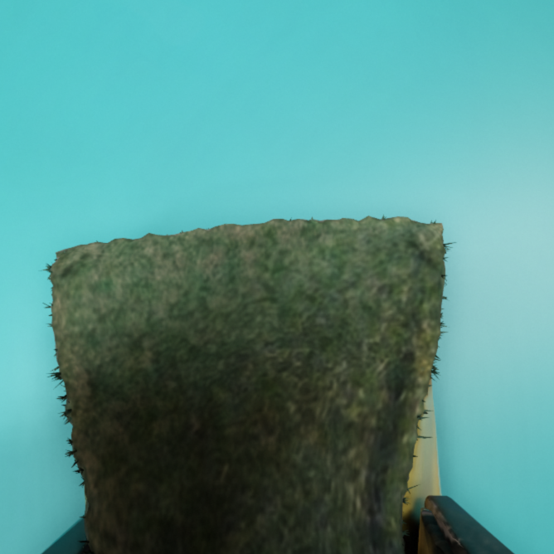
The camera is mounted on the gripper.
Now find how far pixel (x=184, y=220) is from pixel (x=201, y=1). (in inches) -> About 1.6 inches
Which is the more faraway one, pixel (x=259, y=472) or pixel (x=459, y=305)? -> Pixel (x=459, y=305)
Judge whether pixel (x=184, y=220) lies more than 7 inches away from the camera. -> No
